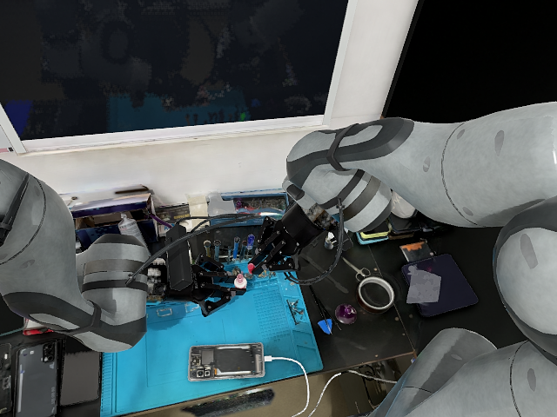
Please tell me the depth of the dark blue pouch at (457, 297) as seen from the camera.
Answer: ~101 centimeters
The dark grey phone at (39, 369) and the spot at (437, 415): which one is nearer to the camera?
Answer: The spot at (437, 415)
What's the camera's distance to the tape roll at (368, 280)?
Answer: ~101 centimeters
Could you check which is nearer to the camera, the spot at (526, 333) or the spot at (165, 387)?
Answer: The spot at (526, 333)
How much distance separates the camera from the spot at (62, 24)?
Answer: ~70 centimeters
